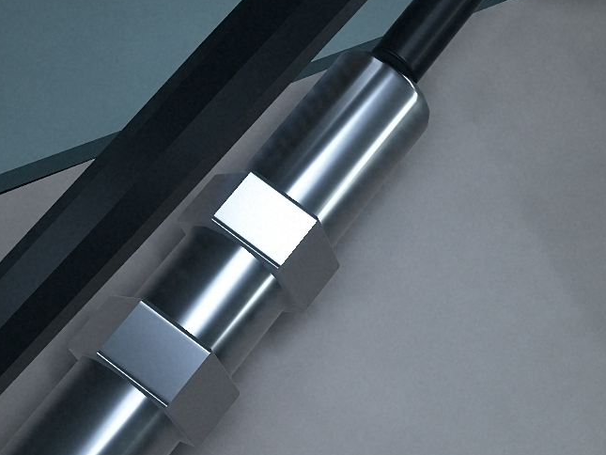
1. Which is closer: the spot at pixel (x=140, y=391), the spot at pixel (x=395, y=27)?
The spot at pixel (x=140, y=391) is closer.
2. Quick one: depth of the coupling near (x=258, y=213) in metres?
About 0.186 m.
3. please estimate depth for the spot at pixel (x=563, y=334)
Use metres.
The camera is 0.212 m from the spot at pixel (x=563, y=334).
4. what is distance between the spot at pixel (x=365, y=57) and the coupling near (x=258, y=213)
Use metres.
Just about 0.037 m.
